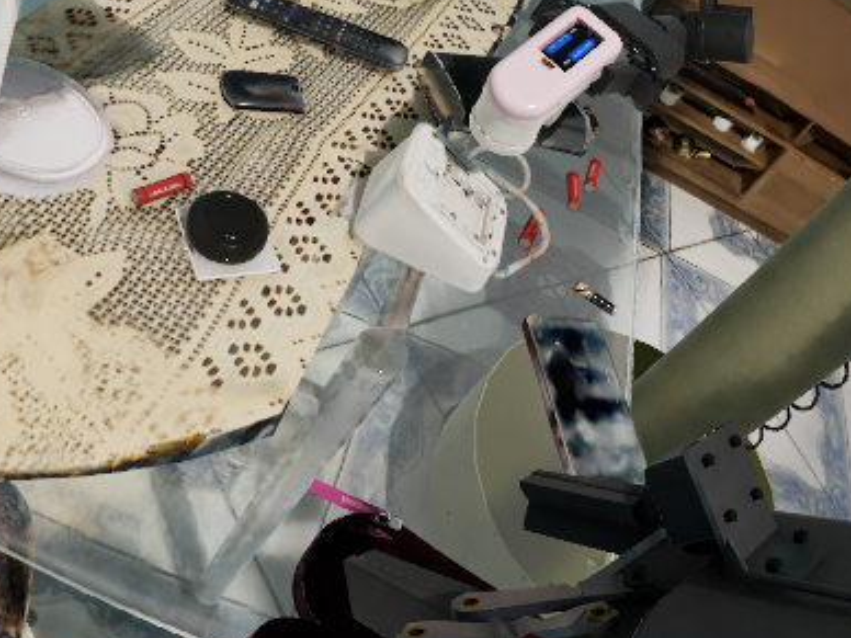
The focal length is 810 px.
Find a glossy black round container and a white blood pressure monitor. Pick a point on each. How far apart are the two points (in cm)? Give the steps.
Glossy black round container: pixel (213, 229), depth ≈ 56.5 cm
White blood pressure monitor: pixel (433, 218), depth ≈ 61.6 cm
Gap in the image plane ≈ 15.8 cm
Depth gap = 61.6 - 56.5 = 5.1 cm
Total distance = √(gap in the image plane² + depth gap²) = √(15.8² + 5.1²) = 16.6 cm
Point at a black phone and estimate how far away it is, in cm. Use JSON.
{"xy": [597, 395], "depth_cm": 64.8}
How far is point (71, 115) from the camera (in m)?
0.60
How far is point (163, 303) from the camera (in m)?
0.55
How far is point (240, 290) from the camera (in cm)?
58.0
